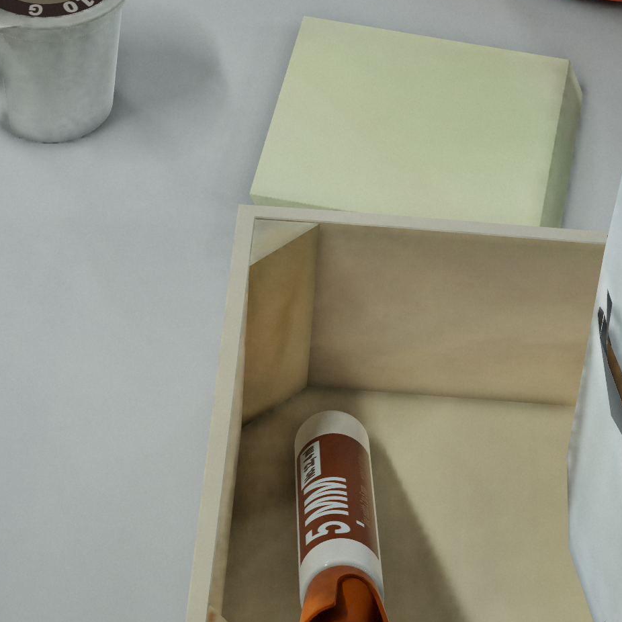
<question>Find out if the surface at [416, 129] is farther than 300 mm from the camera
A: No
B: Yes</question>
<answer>B</answer>
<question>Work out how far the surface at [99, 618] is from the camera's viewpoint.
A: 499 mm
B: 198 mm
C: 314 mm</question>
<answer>A</answer>
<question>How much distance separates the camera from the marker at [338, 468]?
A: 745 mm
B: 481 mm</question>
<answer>B</answer>
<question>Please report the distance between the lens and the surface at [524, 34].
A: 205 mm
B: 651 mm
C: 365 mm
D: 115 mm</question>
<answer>B</answer>
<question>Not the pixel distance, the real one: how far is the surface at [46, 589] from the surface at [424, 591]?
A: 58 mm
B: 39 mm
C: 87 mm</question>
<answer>C</answer>
